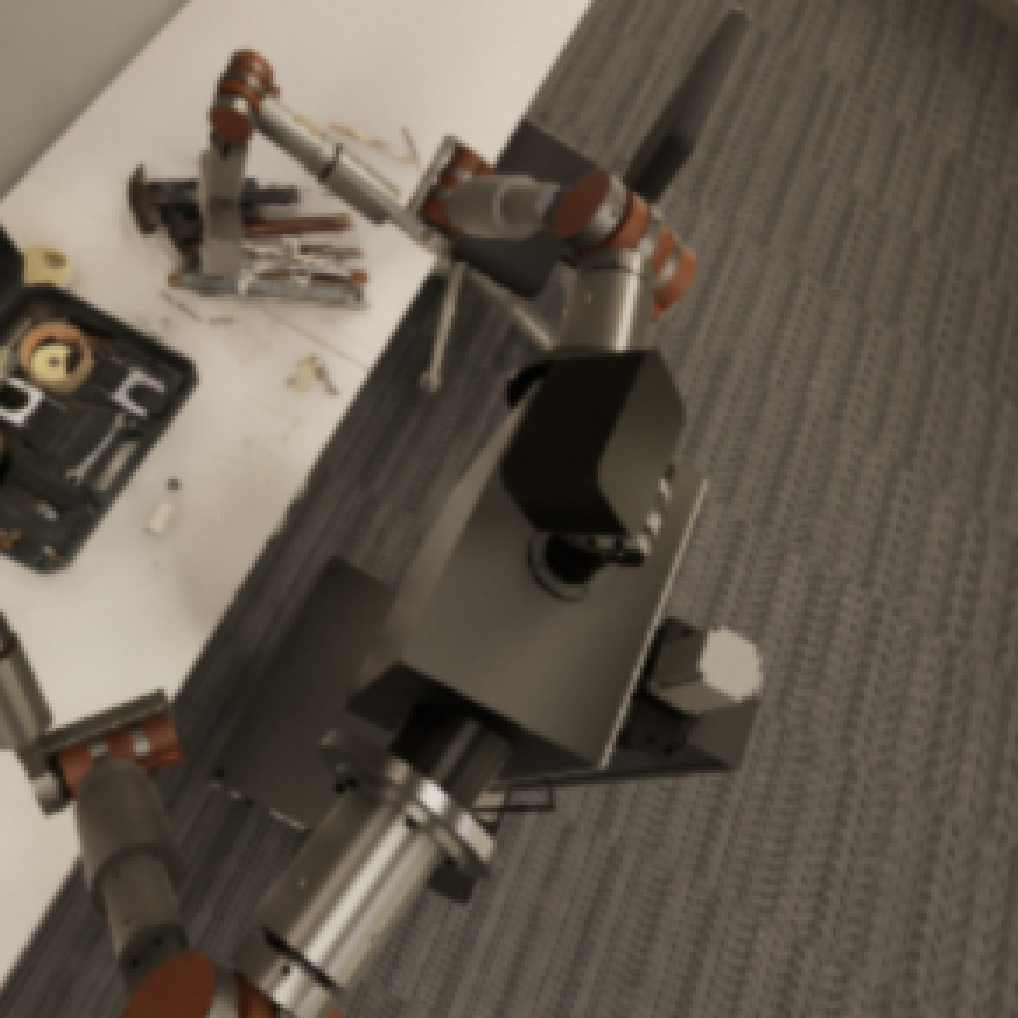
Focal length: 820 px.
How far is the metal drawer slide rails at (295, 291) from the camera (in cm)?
126.2
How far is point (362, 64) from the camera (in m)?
1.519
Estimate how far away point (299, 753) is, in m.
1.480
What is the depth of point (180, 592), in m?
1.142
